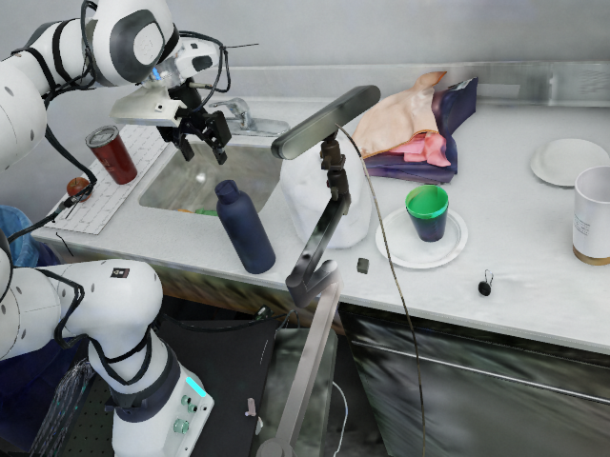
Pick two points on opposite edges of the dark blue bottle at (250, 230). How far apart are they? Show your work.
Real span ≈ 7.2 cm
Edges: (230, 241), (262, 225)
Span in the image = √((262 − 230)² + (241 − 225)²) = 36 px
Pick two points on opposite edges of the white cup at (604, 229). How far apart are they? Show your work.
Real span ≈ 17.4 cm
Edges: (603, 265), (606, 165)
Span in the image = √((606 − 603)² + (265 − 165)²) = 100 px
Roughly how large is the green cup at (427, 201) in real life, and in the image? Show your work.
Real span ≈ 8.0 cm
Edges: (405, 201), (447, 201)
Span in the image = 447 − 405 = 42 px
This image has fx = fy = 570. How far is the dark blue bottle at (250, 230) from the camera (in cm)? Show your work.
Depth = focal length × real span ÷ span in the image = 570 × 7.2 ÷ 36 = 114.0 cm
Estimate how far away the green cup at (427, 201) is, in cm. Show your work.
Depth = focal length × real span ÷ span in the image = 570 × 8.0 ÷ 42 = 108.6 cm
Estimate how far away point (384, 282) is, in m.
1.08
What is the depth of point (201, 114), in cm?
94.1
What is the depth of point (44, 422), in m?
1.17
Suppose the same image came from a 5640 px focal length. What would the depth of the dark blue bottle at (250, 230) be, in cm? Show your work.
Depth = focal length × real span ÷ span in the image = 5640 × 7.2 ÷ 36 = 1128.0 cm
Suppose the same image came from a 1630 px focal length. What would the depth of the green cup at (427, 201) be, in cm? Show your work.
Depth = focal length × real span ÷ span in the image = 1630 × 8.0 ÷ 42 = 310.5 cm
